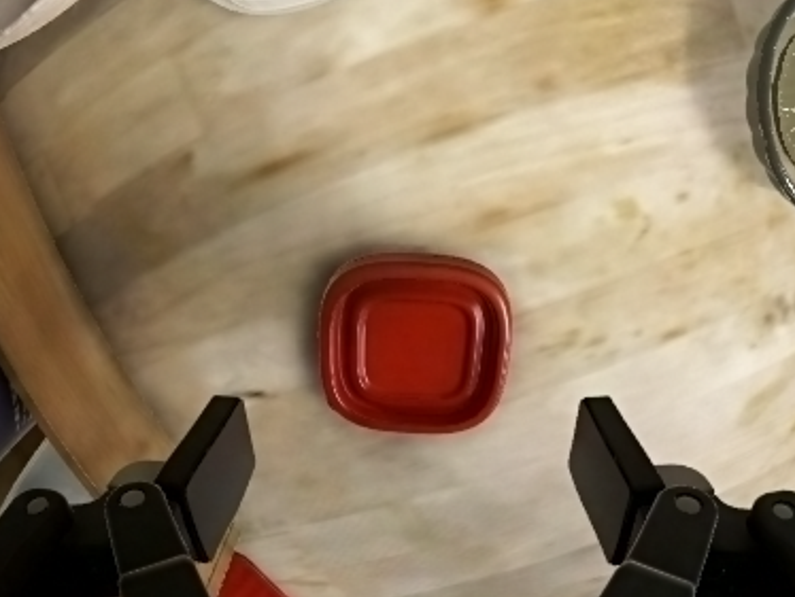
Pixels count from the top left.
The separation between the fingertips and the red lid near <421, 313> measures 1.9 inches.
